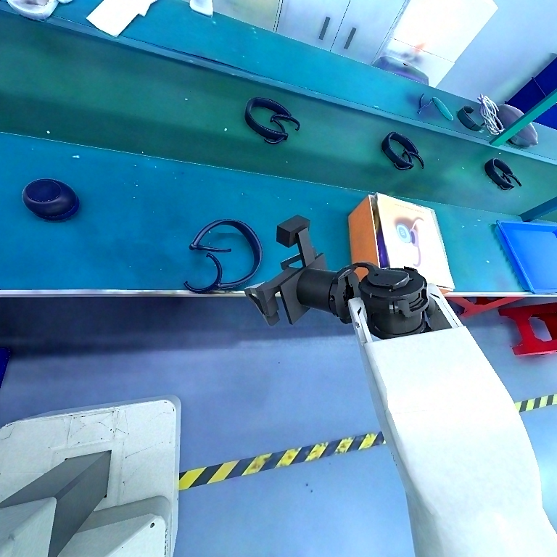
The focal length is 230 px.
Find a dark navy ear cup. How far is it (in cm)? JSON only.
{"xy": [47, 191], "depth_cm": 43.7}
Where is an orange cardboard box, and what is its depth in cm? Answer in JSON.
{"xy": [368, 247], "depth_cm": 58.3}
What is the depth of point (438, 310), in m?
0.237
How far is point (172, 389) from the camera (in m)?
1.061
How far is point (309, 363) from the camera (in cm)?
128.0
